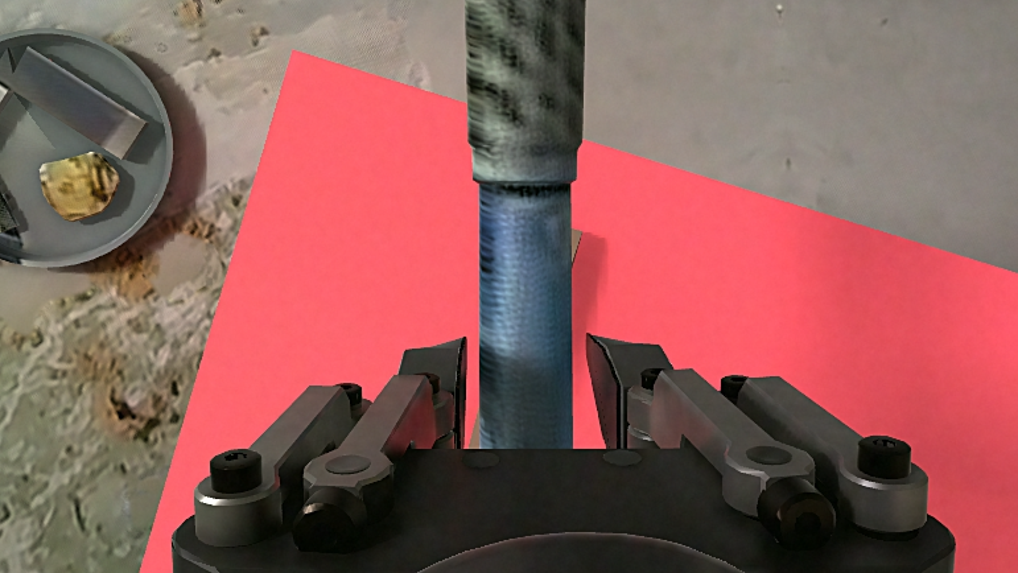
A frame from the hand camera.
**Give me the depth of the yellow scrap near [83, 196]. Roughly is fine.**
75 cm.

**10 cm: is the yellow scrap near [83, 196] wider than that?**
No.

